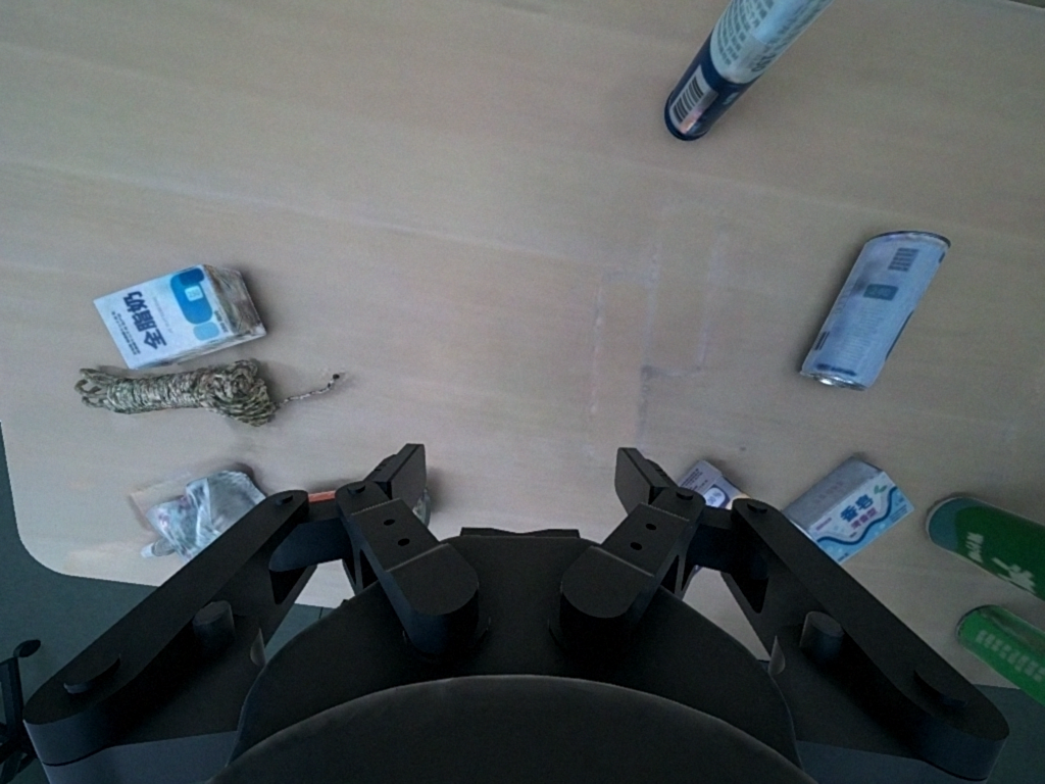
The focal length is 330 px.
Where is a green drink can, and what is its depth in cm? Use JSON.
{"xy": [968, 526], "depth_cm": 33.8}
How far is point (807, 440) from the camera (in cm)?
35.5
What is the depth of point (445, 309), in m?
0.32
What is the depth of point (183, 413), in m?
0.34
